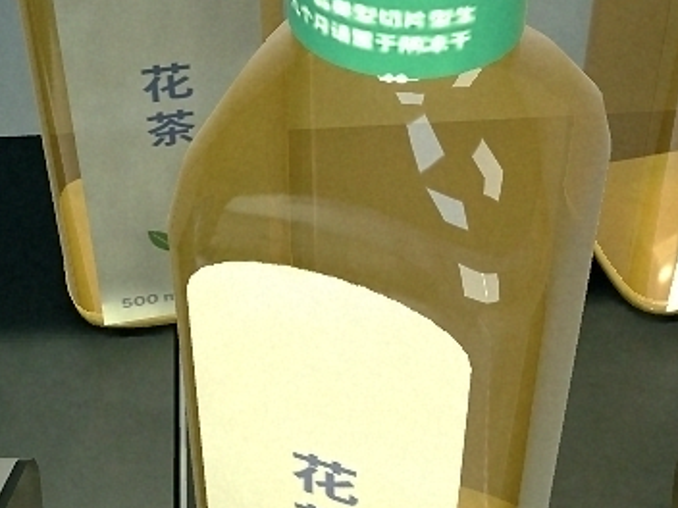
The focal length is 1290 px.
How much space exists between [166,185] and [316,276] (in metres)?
0.132

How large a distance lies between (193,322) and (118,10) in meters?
0.101

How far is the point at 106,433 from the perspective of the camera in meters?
0.305

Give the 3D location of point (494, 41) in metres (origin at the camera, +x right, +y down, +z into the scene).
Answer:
(0.020, -0.027, 0.163)

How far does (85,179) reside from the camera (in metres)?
0.290

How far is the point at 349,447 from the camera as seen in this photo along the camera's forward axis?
191 mm

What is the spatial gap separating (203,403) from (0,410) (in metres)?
0.128

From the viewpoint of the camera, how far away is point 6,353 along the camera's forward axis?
325 millimetres

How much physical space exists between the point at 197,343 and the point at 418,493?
39 mm

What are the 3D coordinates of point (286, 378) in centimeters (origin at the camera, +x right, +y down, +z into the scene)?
(-0.8, 1.8, 18.6)

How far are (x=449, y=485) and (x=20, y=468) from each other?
0.199 feet

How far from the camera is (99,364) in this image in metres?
0.322

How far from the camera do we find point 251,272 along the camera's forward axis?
17.5cm

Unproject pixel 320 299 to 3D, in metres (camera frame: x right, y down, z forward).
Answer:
(-0.002, 0.006, 0.173)

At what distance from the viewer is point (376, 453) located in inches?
7.44

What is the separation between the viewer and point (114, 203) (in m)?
0.296

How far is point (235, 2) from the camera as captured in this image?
0.269m

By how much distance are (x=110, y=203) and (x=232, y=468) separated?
4.22 inches
